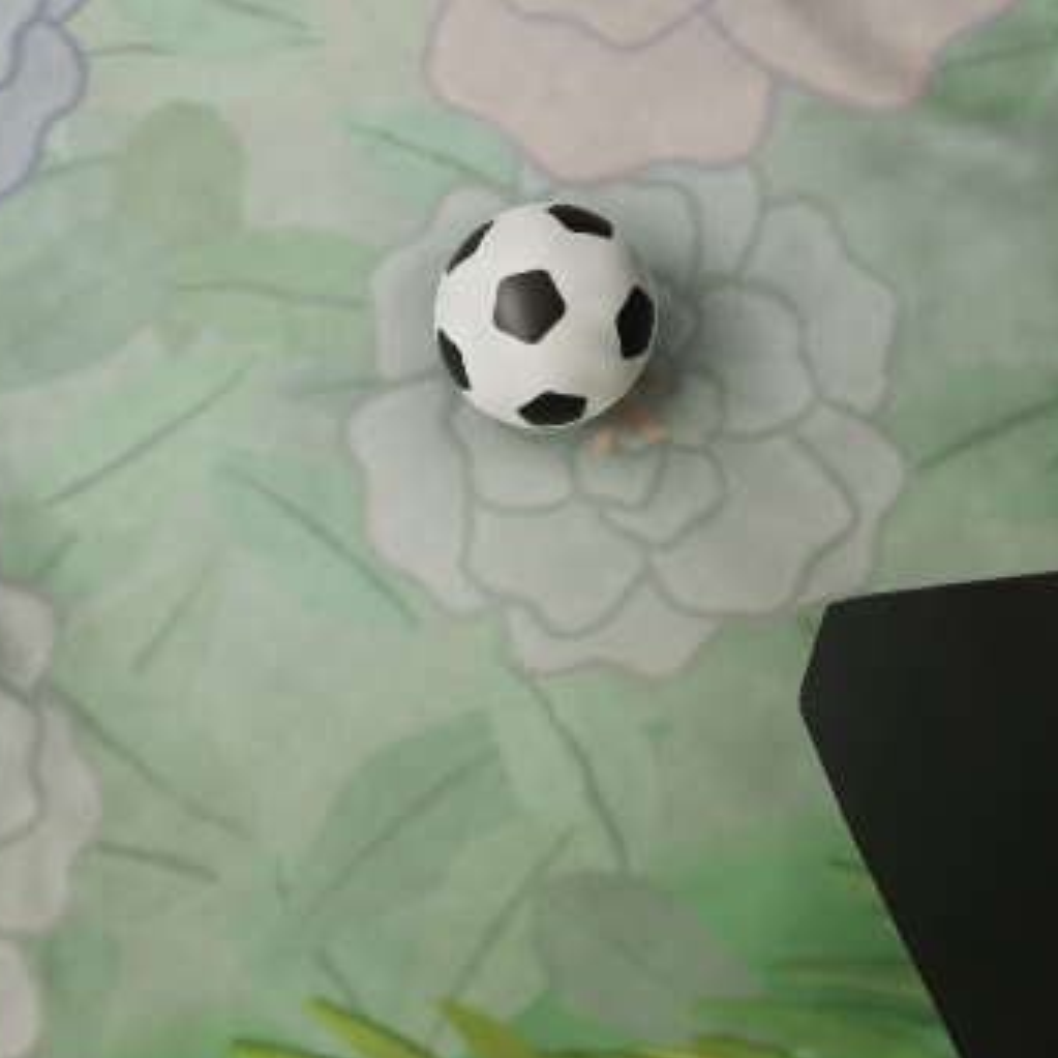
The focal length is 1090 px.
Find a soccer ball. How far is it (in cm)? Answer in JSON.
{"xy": [569, 345], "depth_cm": 15.9}
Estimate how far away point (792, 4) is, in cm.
19.7
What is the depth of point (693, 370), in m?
0.193
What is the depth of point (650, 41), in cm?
19.8
